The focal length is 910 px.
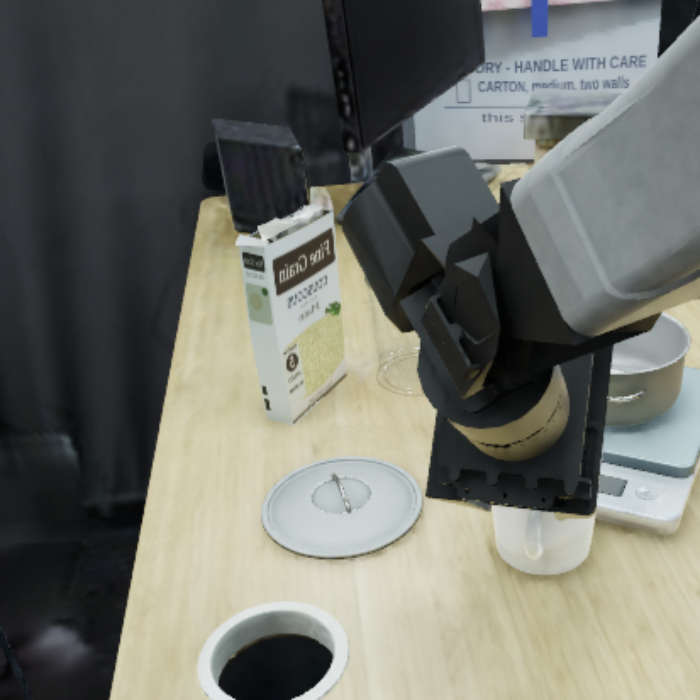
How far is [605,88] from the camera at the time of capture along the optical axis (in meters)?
1.635

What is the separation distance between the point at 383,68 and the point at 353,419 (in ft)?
1.524

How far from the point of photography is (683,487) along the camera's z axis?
0.637 meters

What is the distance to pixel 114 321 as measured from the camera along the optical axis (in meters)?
1.727

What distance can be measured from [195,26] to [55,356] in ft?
2.152

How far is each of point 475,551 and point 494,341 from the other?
350 mm

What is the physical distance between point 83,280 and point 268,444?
1.027 meters

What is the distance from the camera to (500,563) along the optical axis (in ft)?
2.007

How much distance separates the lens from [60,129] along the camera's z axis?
156.4 cm

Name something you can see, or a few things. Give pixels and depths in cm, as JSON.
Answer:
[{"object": "grey lid", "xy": [351, 500], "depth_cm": 67.9}, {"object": "black panel", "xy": [256, 197], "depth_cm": 116.8}]

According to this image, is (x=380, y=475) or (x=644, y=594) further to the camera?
(x=380, y=475)

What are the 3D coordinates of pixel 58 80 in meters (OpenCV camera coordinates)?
(-0.460, -0.425, 1.528)

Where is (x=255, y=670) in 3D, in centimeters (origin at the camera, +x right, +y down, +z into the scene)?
(-16.6, 55.9, 157.2)

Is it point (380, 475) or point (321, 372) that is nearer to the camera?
point (380, 475)

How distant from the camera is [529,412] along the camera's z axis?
0.364 metres

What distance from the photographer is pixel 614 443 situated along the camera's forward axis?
0.674 metres

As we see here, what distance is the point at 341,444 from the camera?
2.487ft

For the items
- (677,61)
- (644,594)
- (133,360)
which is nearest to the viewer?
(677,61)
